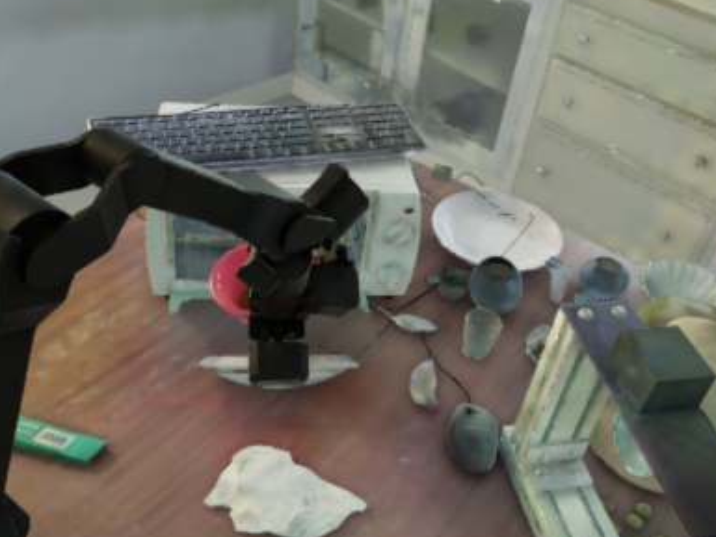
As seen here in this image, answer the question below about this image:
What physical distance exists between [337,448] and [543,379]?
0.875 feet

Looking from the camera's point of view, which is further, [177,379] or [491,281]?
[491,281]

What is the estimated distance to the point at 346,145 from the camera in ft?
3.54

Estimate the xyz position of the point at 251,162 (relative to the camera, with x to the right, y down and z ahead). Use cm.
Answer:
(-14.0, -13.9, 103.5)

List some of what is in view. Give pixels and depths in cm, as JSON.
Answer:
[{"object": "drawer", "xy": [666, 144], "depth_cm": 226.2}, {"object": "white crumpled paper towel", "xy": [263, 471], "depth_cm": 90.3}, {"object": "blue-grey round container", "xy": [488, 290], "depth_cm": 114.1}, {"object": "cupboard door", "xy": [482, 97], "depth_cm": 266.7}]

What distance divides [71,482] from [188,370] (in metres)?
0.21

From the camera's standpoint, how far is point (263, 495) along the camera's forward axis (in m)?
0.88

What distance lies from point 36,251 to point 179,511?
1.673 feet

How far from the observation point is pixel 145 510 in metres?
0.86

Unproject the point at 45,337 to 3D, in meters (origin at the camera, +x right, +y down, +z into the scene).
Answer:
(-0.419, 0.092, 1.043)

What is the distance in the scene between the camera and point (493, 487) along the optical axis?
935mm

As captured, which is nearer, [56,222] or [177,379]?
[56,222]

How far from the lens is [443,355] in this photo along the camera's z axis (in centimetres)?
109.9

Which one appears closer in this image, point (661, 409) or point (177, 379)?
point (661, 409)

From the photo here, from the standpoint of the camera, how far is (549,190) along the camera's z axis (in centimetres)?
260.5

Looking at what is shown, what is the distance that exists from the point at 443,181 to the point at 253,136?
0.48 metres

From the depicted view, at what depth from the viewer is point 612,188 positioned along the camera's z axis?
243.8cm

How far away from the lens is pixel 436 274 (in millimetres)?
1237
